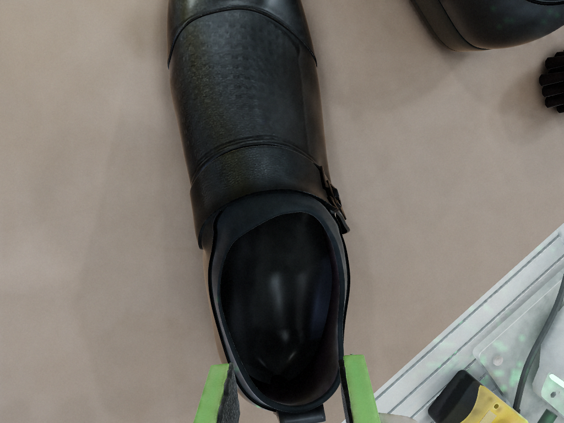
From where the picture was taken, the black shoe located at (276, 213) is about 16.3 cm away.
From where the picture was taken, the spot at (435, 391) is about 51.3 cm away.
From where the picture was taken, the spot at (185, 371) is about 27.8 cm away.
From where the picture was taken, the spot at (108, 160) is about 23.9 cm away.
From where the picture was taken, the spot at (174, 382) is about 27.7 cm away.
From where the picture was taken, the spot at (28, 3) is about 21.4 cm away.
